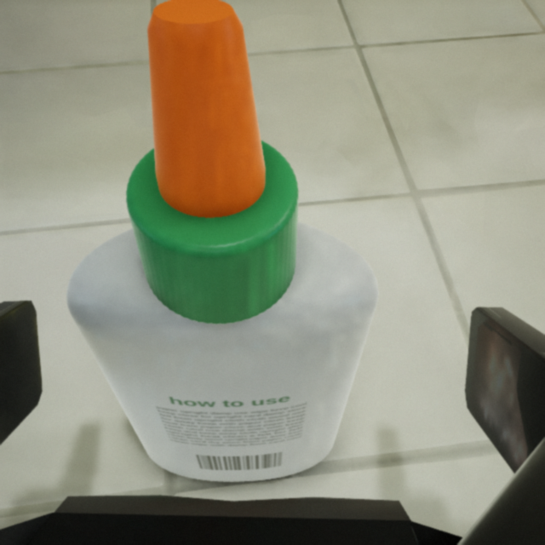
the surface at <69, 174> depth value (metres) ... 0.246
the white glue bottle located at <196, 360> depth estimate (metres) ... 0.102
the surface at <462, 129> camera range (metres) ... 0.266
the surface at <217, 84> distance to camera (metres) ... 0.064
